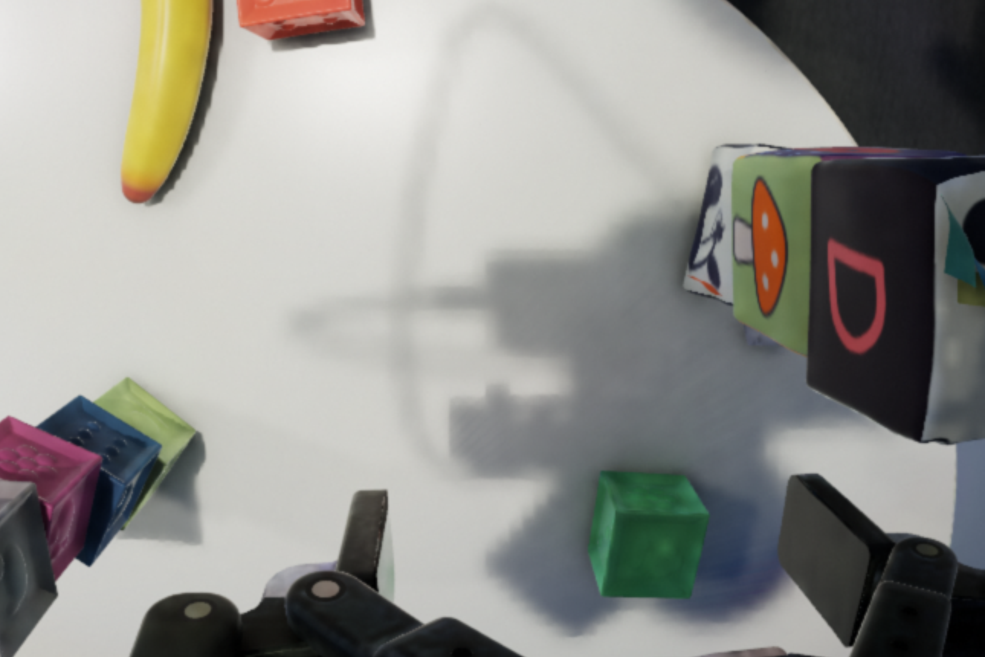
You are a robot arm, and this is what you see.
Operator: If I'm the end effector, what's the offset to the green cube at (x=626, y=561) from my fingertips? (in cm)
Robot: right by 7.4, down by 13.3 and forward by 20.9
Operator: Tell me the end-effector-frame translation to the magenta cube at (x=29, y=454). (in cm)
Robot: left by 21.2, down by 4.3 and forward by 13.9
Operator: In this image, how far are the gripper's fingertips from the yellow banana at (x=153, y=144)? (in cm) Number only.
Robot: 30.4
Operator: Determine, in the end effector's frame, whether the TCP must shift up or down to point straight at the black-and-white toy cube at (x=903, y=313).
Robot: up
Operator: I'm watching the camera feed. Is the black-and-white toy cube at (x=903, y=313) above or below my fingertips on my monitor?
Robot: Above.
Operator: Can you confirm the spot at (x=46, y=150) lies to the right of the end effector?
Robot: No.
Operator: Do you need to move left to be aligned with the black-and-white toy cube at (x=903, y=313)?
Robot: No.
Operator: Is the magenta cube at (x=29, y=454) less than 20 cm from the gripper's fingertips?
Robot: No.
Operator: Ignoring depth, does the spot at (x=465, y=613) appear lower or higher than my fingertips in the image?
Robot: Lower.
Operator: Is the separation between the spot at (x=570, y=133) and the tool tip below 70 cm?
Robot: Yes.
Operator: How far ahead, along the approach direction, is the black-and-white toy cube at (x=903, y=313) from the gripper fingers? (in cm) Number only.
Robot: 3.2
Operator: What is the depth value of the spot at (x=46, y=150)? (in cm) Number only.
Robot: 39.1
